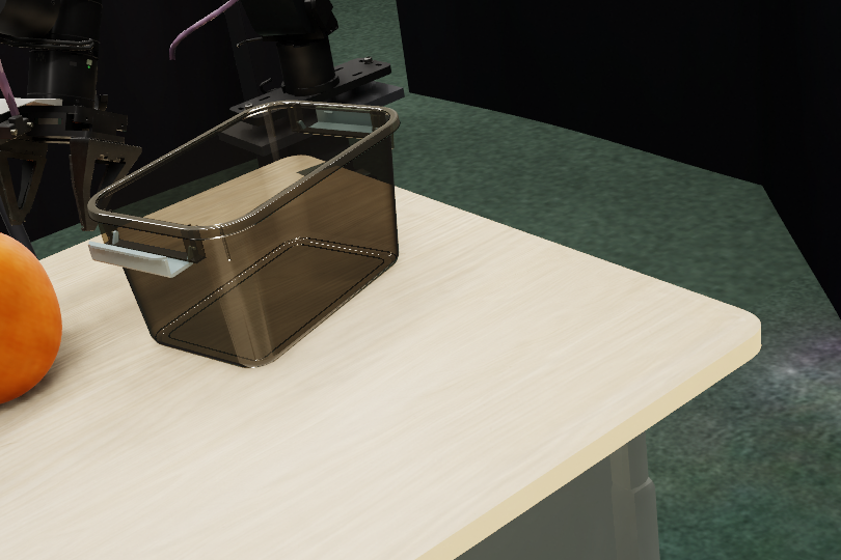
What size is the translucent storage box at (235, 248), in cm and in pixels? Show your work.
Actual size ≈ 23.1 cm
Endpoints: (137, 303), (392, 162)
Apparent size = √((392 - 137)² + (303 - 162)²) = 291 px
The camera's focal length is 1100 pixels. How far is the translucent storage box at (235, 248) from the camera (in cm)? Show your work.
Depth = focal length × actual size / apparent size = 1100 × 23.1 / 291 = 87.3 cm
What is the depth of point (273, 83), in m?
2.556
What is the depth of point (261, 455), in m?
0.726
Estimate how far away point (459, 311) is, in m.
0.845
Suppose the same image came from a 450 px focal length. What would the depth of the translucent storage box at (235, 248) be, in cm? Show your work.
Depth = focal length × actual size / apparent size = 450 × 23.1 / 291 = 35.7 cm
